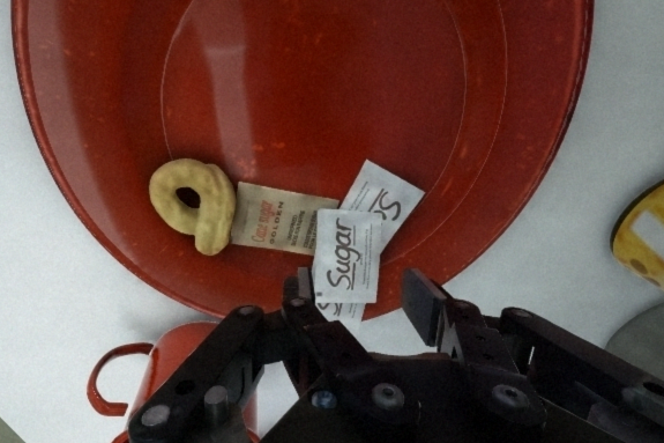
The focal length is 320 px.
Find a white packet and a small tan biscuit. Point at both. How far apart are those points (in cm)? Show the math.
White packet: at (337, 277), depth ≈ 20.5 cm
Small tan biscuit: at (216, 196), depth ≈ 16.9 cm
Gap across the image ≈ 8.2 cm
Depth gap = 20.5 − 16.9 = 3.6 cm
Total distance = √(gap across the image² + depth gap²) = √(8.2² + 3.6²) = 9.0 cm
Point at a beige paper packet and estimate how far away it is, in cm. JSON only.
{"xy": [280, 215], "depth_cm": 19.5}
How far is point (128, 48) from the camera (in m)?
0.138
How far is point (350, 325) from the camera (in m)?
0.221
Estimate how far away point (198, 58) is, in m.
0.151
